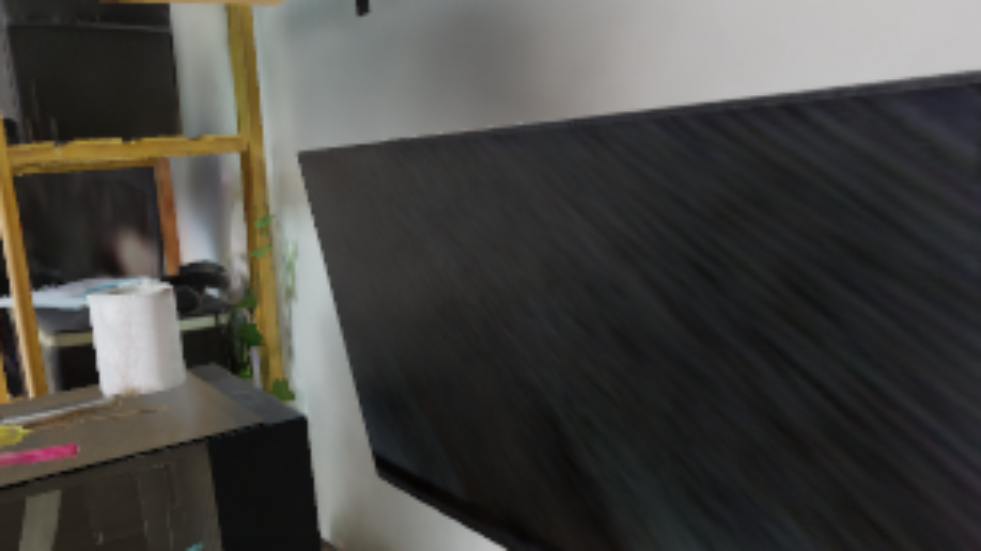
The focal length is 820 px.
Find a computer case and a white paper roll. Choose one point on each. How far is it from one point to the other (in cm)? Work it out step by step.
Computer case: at (126, 440), depth ≈ 68.4 cm
White paper roll: at (120, 337), depth ≈ 81.4 cm
Difference across the image ≈ 10.2 cm
Depth difference = 81.4 − 68.4 = 13.0 cm
Straight-line distance = √(difference across the image² + depth difference²) = √(10.2² + 13.0²) = 16.5 cm
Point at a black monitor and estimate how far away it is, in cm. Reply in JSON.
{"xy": [863, 360], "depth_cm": 29.2}
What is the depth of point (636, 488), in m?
0.424
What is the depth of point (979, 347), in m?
0.257
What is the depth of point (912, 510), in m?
0.297
